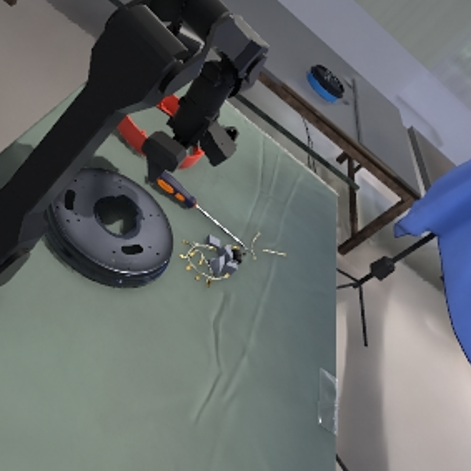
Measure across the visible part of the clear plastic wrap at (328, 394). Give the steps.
True size ~ 10.6 cm
Endpoints: (327, 428), (329, 374)
Apparent size = sqrt((329 - 327)**2 + (428 - 374)**2) = 54 px
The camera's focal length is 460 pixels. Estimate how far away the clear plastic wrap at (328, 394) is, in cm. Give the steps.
Depth = focal length * true size / apparent size = 460 * 10.6 / 54 = 90.3 cm
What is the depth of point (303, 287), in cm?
104.4
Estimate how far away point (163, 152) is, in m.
0.685
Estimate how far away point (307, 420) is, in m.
0.815
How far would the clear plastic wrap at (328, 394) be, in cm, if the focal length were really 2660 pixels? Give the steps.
Depth = focal length * true size / apparent size = 2660 * 10.6 / 54 = 522.1 cm
